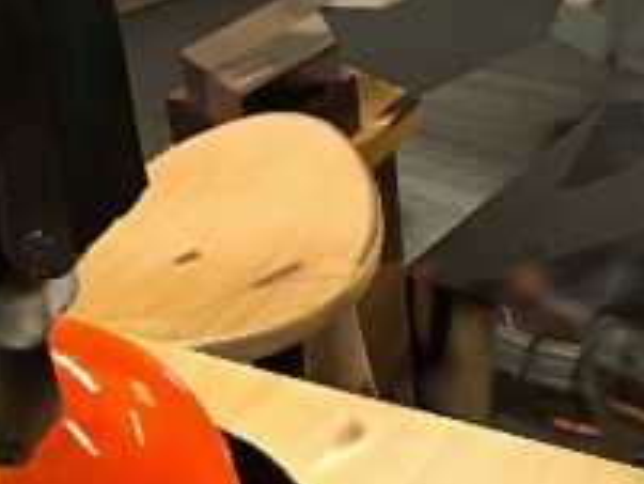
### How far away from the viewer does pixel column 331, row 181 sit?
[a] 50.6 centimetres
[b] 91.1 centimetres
[b]

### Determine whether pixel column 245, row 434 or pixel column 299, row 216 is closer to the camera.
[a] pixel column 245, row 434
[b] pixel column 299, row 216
[a]

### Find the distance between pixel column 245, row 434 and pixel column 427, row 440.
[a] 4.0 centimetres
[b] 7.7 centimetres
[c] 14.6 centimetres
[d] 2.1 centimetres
[b]

